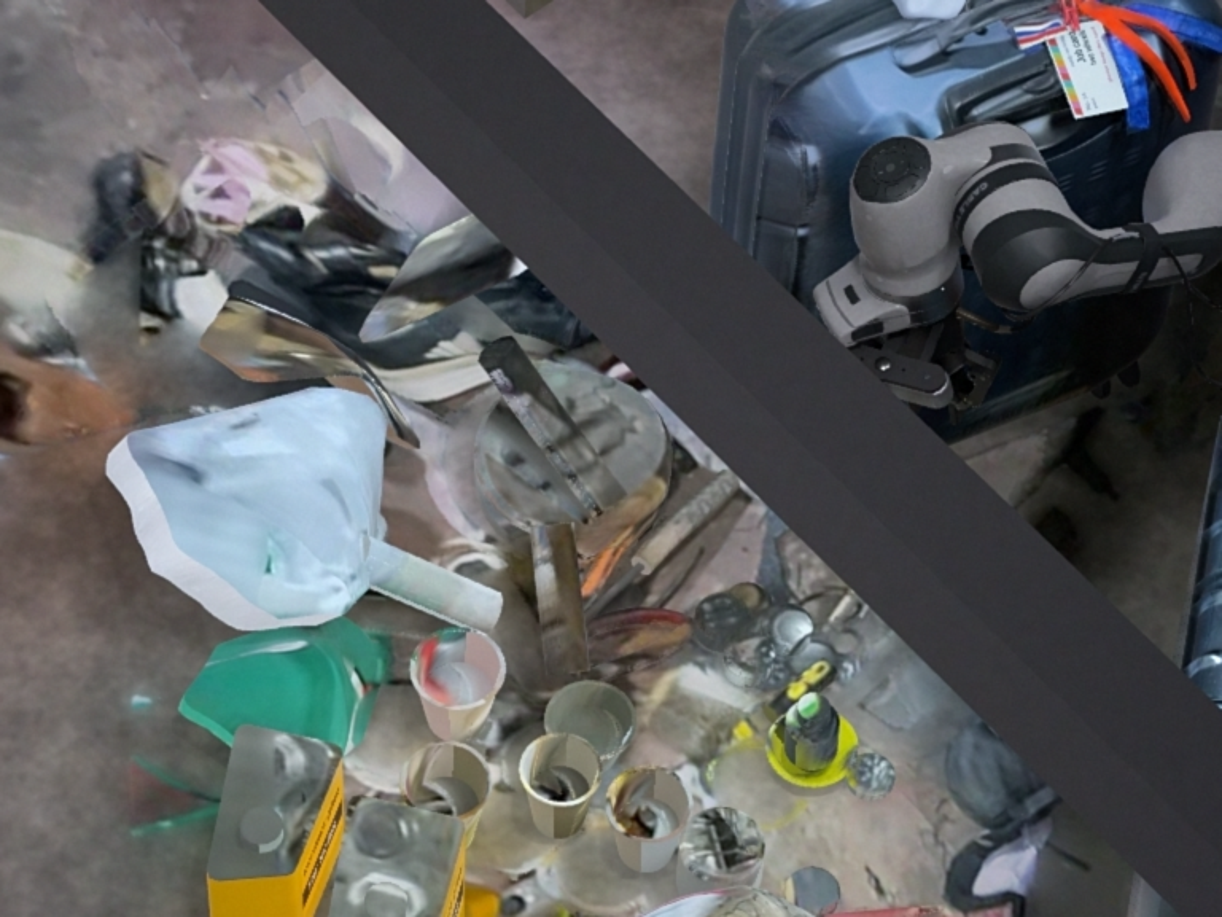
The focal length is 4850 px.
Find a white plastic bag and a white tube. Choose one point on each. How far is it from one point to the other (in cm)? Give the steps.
White plastic bag: at (280, 487), depth ≈ 470.0 cm
White tube: at (398, 575), depth ≈ 472.0 cm
Gap across the image ≈ 14.2 cm
Depth gap = 472.0 - 470.0 = 2.0 cm
Straight-line distance = sqrt(gap across the image^2 + depth gap^2) = sqrt(14.2^2 + 2.0^2) = 14.3 cm
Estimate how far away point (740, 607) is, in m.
4.79
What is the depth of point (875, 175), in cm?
419.9
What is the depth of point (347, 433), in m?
4.78
